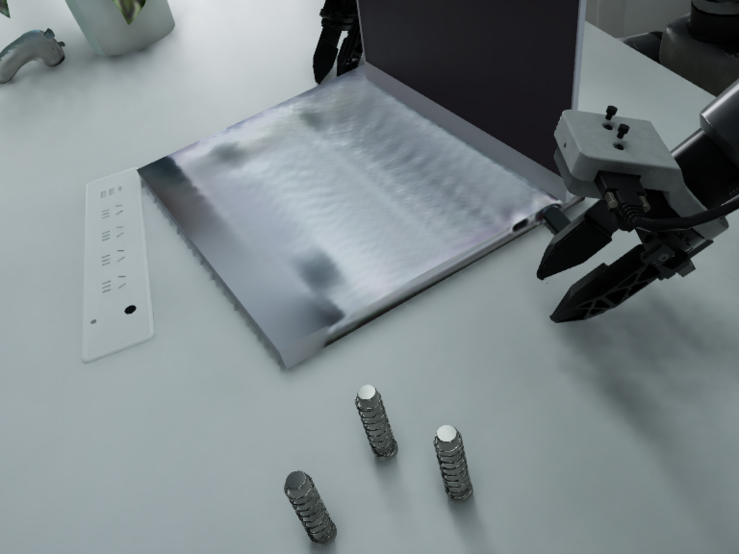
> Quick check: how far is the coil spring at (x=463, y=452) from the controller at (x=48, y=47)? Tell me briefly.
~997 mm
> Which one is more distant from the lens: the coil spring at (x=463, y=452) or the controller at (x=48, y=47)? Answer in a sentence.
The controller is deeper.
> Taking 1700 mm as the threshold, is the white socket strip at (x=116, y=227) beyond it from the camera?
no
